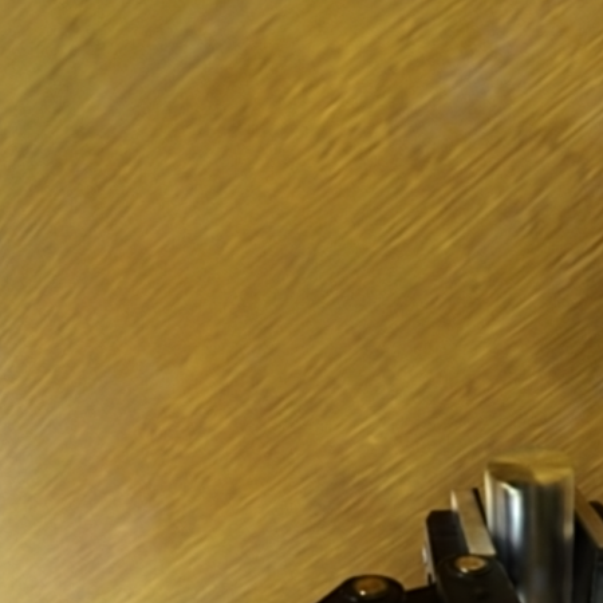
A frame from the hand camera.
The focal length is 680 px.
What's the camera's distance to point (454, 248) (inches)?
6.6 inches
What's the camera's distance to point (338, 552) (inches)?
7.4 inches
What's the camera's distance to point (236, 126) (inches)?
6.4 inches
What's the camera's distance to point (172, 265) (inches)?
6.7 inches
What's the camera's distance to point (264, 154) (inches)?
6.4 inches
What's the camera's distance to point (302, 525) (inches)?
7.3 inches
